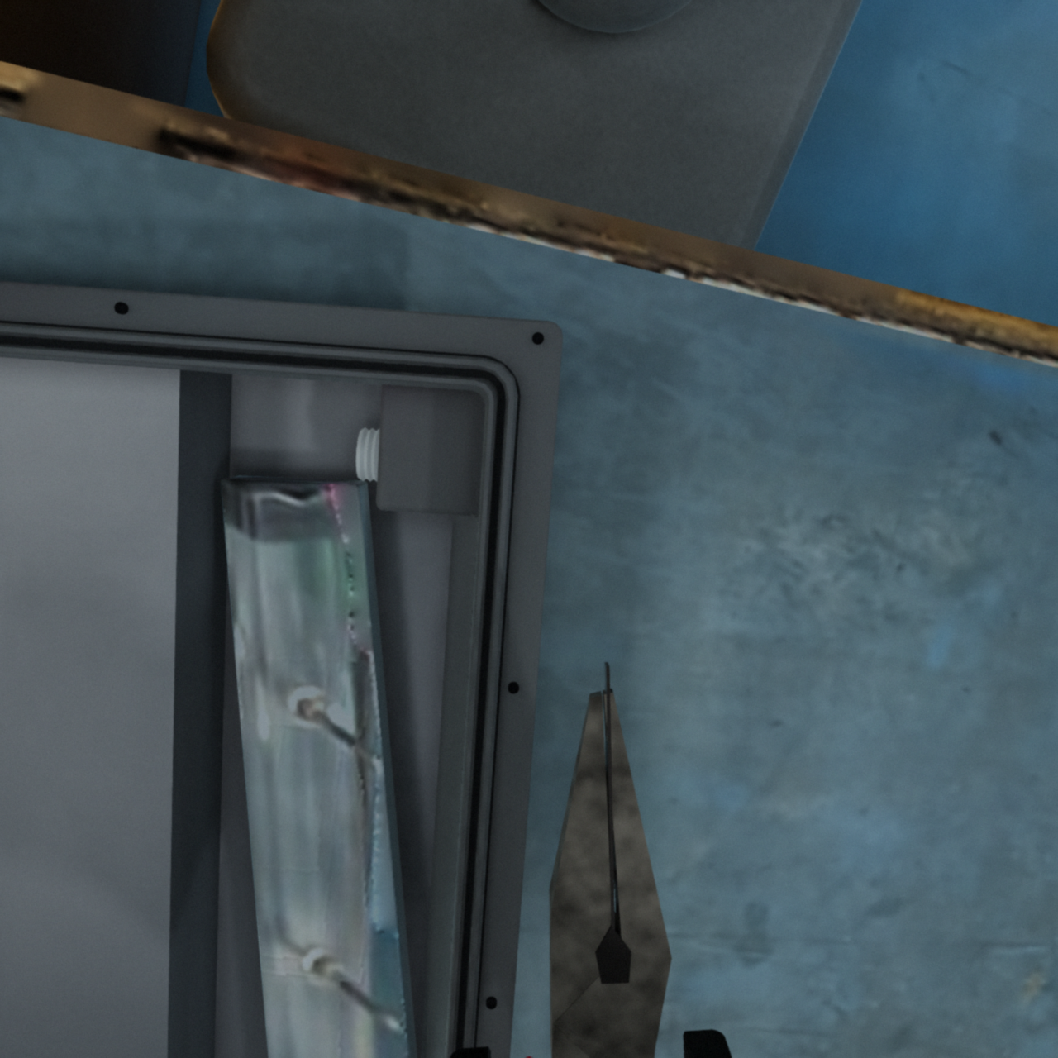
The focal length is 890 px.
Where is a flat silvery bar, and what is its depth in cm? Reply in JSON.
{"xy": [294, 803], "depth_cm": 20.7}
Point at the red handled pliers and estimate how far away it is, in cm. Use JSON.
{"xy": [623, 1009], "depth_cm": 16.2}
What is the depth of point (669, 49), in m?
0.728
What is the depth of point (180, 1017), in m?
0.204
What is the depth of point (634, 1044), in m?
0.163
